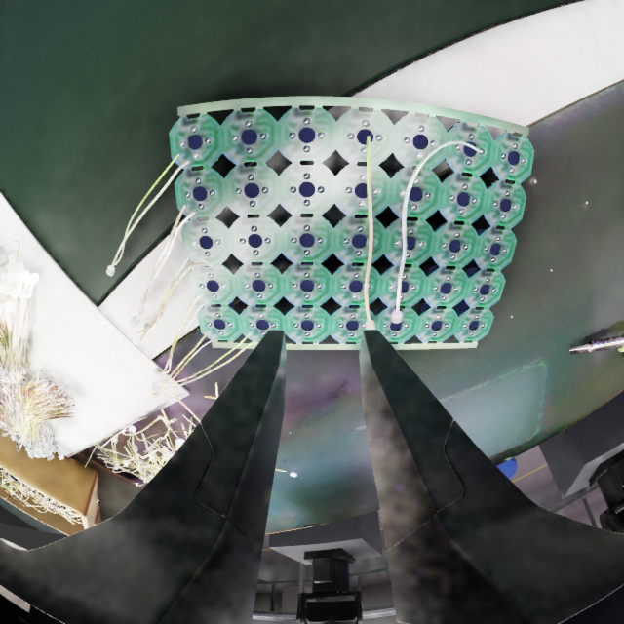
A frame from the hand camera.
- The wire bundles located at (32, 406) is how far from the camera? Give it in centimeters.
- Looks like 17 centimeters.
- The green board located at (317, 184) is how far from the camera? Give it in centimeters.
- Looks like 10 centimeters.
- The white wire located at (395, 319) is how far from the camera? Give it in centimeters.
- Looks like 12 centimeters.
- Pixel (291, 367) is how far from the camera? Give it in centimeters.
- Looks like 17 centimeters.
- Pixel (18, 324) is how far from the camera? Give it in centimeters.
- Looks like 14 centimeters.
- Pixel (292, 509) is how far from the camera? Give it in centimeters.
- Looks like 28 centimeters.
